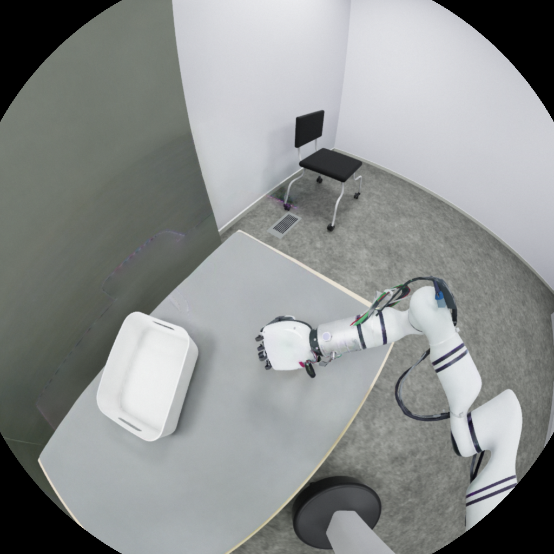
Report the depth value at the office chair located at x=344, y=167.
A: 91.9 centimeters
B: 157.1 centimeters

B: 157.1 centimeters

From the camera, how far is the white box located at x=134, y=396?
A: 42.3 centimeters
B: 23.4 centimeters

A: 42.3 centimeters

Pixel x=188, y=207 is how far from the camera?
A: 120.1 centimeters
B: 83.3 centimeters

A: 120.1 centimeters

